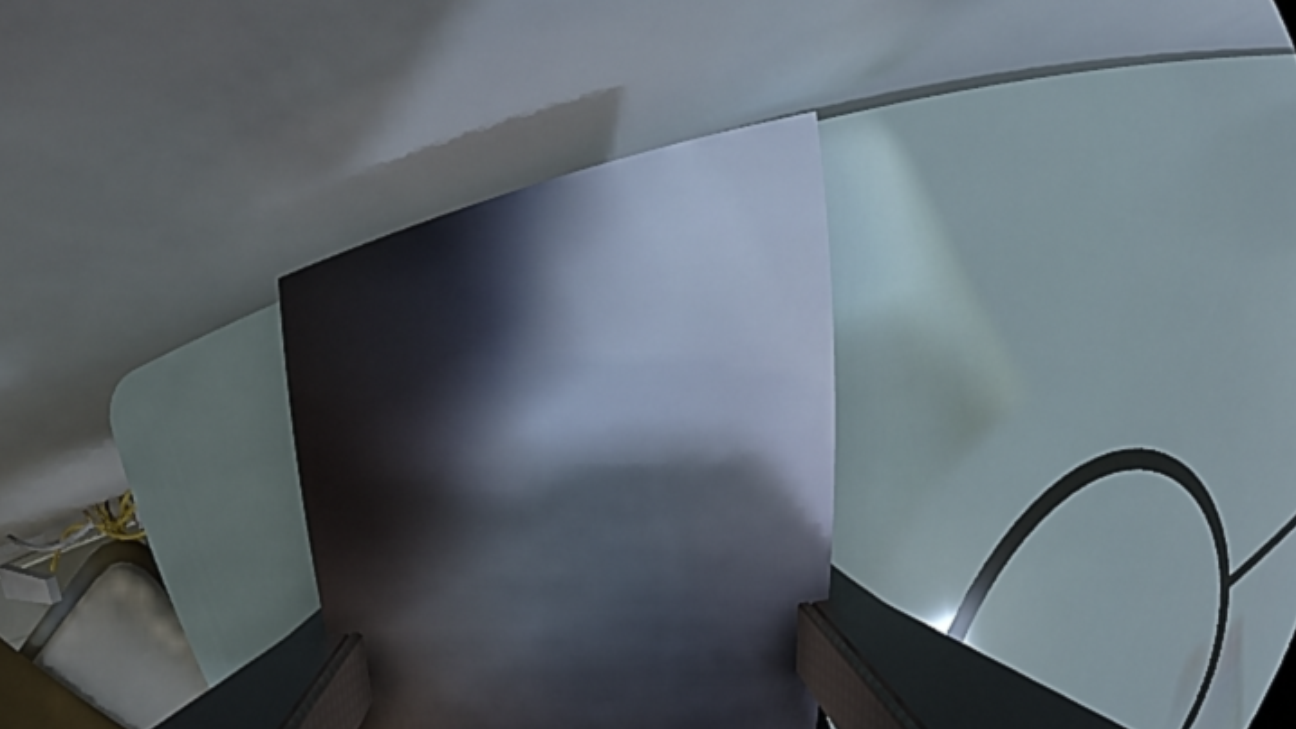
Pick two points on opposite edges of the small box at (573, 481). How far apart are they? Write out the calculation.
True size ≈ 5.7 cm
Edges: (303, 502), (833, 461)
Apparent size = √((833 − 303)² + (502 − 461)²) = 532 px
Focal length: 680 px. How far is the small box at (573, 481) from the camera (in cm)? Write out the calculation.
Distance = focal length × true size / apparent size = 680 × 5.7 / 532 = 7.3 cm
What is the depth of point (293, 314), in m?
0.07
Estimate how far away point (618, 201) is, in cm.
6.6
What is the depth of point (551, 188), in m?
0.07
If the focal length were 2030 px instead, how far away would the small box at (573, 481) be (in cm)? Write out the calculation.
Distance = focal length × true size / apparent size = 2030 × 5.7 / 532 = 21.8 cm
